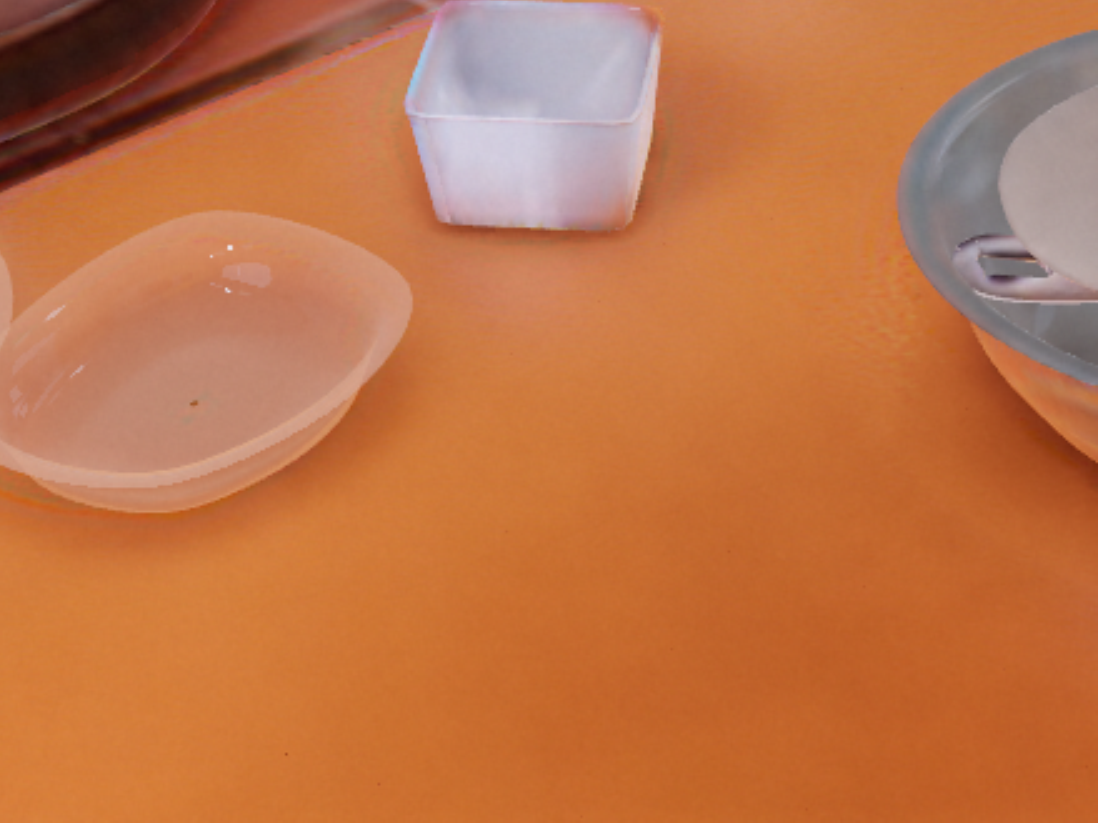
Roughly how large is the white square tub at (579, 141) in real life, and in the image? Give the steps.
True size ≈ 8.6 cm
Edges: (405, 108), (652, 119)
Size in pixels = √((652 − 405)² + (119 − 108)²) = 247 px
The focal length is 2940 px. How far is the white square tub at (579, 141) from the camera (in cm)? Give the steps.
Distance = focal length × true size ÷ size in pixels = 2940 × 8.6 ÷ 247 = 102.4 cm
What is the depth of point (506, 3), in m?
1.069
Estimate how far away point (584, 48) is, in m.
1.068
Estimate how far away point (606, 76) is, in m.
1.070
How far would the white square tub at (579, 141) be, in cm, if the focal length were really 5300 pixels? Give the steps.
Distance = focal length × true size ÷ size in pixels = 5300 × 8.6 ÷ 247 = 184.5 cm
